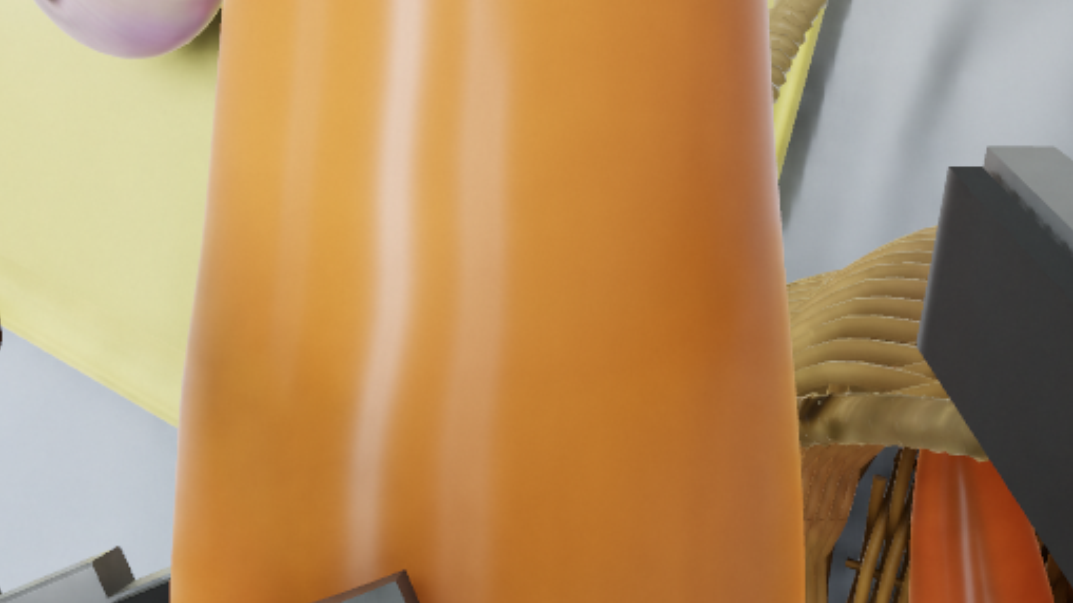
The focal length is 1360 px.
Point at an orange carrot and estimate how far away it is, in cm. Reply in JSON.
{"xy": [551, 357], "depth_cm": 8.0}
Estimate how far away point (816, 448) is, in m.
0.33
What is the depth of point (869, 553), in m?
0.34
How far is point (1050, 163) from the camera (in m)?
0.08
